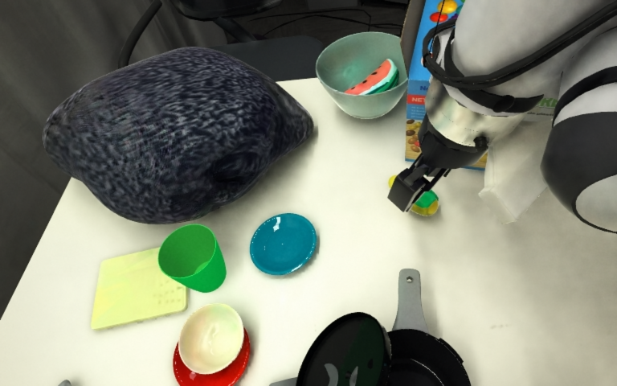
Operator: Nearer to camera: the green plastic cup at x=204, y=264, or the cream bowl at x=208, y=348?
Robot: cream bowl
Operator: Please estimate how far the green plastic cup at x=204, y=264 lies from the small blue plate at x=283, y=256. [centimetres] Just the number.
Robot: 11.8
Operator: Estimate the camera's range to the yellow cutting board at x=121, y=298. [centimetres] Just the number.
Robot: 57.4
Operator: Assess if the point at x=45, y=121 is at a larger distance from the camera than the small blue plate at x=283, y=256.
Robot: Yes
Operator: So how far away from us is the point at x=345, y=78 in this picture in centimetres? Just the number.
Robot: 74.2
Operator: Which object lies further away from the lens, the point at x=39, y=112 or the point at x=138, y=132?
Robot: point at x=39, y=112
Operator: Find the distance between the point at x=489, y=230 and the camera. [centimetres] Just the number.
Robot: 55.2
Operator: Checking: how far is the point at x=117, y=339 from my camera right now in centimetres? Just the number.
Robot: 54.9
